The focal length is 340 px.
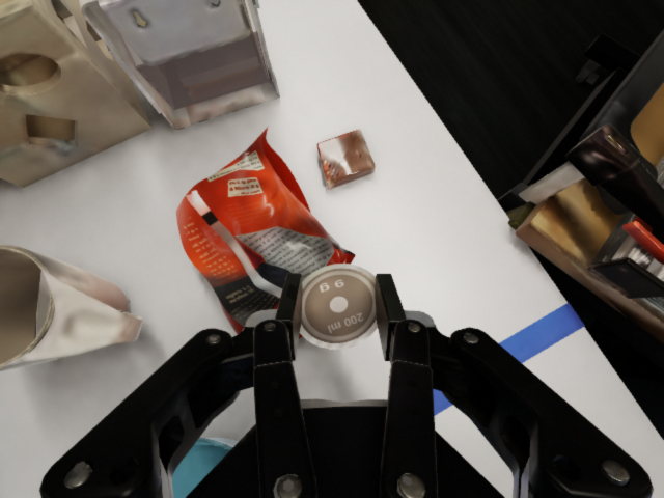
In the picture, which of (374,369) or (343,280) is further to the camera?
(374,369)

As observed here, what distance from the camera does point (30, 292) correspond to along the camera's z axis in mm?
272

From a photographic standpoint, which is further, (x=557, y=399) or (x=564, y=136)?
(x=564, y=136)

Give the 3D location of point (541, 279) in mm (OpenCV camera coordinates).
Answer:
(195, 29, 312)

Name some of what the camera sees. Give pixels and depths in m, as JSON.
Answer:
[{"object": "small white cup", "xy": [343, 294], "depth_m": 0.166}]

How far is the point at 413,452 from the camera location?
0.249 feet

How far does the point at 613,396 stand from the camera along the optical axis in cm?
29.1

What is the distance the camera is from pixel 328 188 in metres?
0.329

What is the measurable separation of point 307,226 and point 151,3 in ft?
0.589

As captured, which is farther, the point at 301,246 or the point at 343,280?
the point at 301,246

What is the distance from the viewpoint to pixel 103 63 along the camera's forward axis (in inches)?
11.55

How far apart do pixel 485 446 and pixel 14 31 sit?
463 mm

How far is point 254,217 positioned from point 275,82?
0.548 ft

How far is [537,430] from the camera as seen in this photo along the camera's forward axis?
3.40 inches

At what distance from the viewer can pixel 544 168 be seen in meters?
0.901

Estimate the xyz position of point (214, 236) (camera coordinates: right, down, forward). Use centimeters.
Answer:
(-8.7, -1.0, 24.9)

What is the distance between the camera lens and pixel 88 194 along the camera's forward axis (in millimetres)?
336

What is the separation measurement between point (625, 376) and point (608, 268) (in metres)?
0.289
